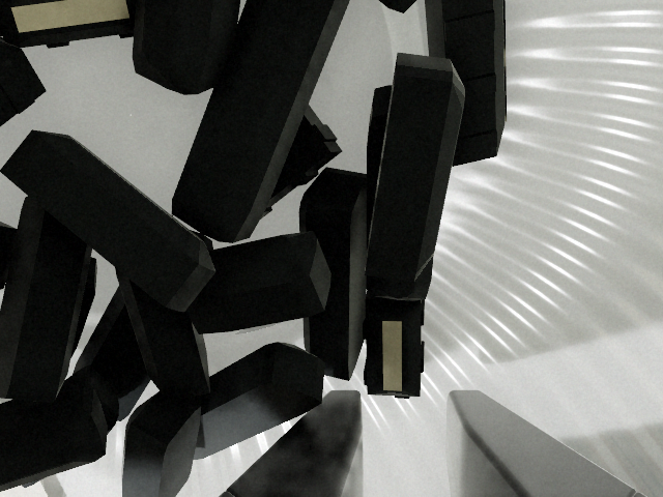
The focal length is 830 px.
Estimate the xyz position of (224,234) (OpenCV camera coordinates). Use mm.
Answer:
(-10, -1, 81)

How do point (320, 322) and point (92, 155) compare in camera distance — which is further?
point (320, 322)

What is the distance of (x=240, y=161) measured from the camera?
0.258ft

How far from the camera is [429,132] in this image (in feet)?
0.249

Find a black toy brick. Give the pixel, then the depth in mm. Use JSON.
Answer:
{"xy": [265, 83], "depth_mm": 77}

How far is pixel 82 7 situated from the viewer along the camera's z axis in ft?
0.244

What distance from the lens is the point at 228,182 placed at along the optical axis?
0.260 ft

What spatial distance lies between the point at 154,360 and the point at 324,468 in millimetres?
24

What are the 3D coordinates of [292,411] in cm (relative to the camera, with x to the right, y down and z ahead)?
(-0.5, 1.9, 9.7)

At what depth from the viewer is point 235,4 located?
0.076 metres

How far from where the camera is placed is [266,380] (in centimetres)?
9.1

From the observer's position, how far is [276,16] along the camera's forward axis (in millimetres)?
76

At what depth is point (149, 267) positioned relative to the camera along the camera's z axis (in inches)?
3.00

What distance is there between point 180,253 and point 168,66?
1.7cm

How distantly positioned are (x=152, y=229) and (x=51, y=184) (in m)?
0.011

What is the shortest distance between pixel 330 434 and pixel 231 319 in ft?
0.057
